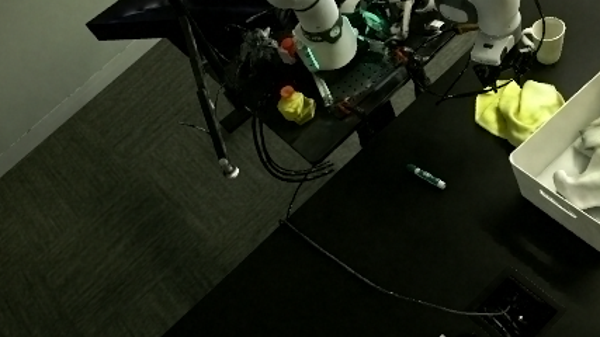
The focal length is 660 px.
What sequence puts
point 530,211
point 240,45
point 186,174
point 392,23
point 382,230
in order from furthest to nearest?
point 186,174
point 240,45
point 392,23
point 382,230
point 530,211

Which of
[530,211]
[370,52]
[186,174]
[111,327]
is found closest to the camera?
[530,211]

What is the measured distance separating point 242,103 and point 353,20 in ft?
1.407

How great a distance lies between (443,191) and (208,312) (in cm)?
69.1

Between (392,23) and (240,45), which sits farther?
(240,45)

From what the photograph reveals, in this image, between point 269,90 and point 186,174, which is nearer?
point 269,90

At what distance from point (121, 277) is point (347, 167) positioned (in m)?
1.426

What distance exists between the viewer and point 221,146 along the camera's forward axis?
1.467 m

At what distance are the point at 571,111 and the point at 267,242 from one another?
83.6 cm

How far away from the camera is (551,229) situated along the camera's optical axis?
5.058ft

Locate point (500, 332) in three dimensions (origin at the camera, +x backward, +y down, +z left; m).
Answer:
(-1.479, 0.372, -0.456)

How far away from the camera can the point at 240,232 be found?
274.5 cm

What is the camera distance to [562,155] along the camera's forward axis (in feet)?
5.347

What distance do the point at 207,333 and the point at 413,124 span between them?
79.7 centimetres

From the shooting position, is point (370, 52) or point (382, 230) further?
point (370, 52)

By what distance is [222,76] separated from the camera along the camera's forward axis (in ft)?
6.509

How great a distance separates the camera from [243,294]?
172.5 centimetres

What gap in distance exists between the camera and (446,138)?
5.826ft

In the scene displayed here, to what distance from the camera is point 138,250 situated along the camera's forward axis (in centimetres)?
287.8

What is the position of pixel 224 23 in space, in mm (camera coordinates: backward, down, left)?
(-2172, -476, 249)

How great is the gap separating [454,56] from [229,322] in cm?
169.2

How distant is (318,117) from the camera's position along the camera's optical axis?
190.8 cm

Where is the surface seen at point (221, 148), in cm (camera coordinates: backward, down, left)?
(-146.5, -4.5, 17.5)
